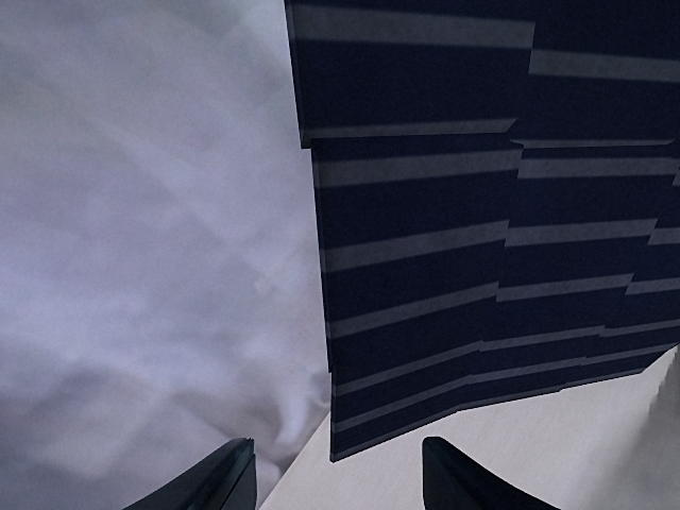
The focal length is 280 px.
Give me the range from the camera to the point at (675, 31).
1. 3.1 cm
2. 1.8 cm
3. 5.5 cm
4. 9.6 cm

4. 9.6 cm

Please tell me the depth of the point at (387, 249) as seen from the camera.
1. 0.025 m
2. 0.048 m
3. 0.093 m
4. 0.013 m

3. 0.093 m

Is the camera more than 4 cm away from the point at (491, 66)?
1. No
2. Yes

2. Yes

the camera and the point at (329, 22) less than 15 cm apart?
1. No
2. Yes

2. Yes

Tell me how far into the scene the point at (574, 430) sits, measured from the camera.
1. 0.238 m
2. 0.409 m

1. 0.238 m

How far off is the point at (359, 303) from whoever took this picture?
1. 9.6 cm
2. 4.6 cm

1. 9.6 cm

